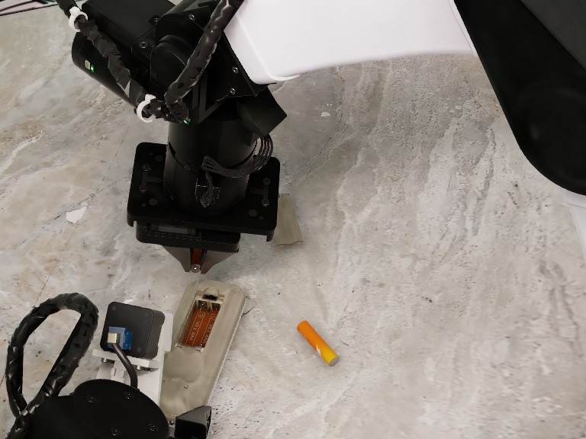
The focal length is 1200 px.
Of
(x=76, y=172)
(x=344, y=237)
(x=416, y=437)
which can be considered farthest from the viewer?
(x=76, y=172)

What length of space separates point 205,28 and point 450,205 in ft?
1.41

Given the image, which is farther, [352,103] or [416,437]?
[352,103]

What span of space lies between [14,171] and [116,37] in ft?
1.15

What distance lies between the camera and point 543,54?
0.50 m

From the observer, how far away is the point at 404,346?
2.990 feet

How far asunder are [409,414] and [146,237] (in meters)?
0.23

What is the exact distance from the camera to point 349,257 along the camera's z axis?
97.6 cm

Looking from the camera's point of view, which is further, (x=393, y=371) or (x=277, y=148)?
(x=277, y=148)

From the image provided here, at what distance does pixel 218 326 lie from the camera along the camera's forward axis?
35.69 inches

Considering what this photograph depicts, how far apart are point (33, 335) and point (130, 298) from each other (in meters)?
0.08

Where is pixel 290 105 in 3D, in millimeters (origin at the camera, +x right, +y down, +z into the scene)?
(-2, -106, 1109)

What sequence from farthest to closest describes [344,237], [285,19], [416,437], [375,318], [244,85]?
1. [344,237]
2. [375,318]
3. [416,437]
4. [244,85]
5. [285,19]

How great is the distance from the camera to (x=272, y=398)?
2.897 feet

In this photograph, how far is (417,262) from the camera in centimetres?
96.9

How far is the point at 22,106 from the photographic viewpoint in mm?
1124

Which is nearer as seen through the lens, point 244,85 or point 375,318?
point 244,85

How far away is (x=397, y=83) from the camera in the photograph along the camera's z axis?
3.690 ft

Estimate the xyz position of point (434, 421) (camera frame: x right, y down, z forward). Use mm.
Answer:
(102, 146, 863)

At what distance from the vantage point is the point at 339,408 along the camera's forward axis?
875 millimetres

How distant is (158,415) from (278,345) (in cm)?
24.3

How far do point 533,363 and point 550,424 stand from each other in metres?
0.06

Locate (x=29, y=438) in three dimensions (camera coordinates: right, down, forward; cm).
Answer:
(-14.5, 12.1, 65.8)
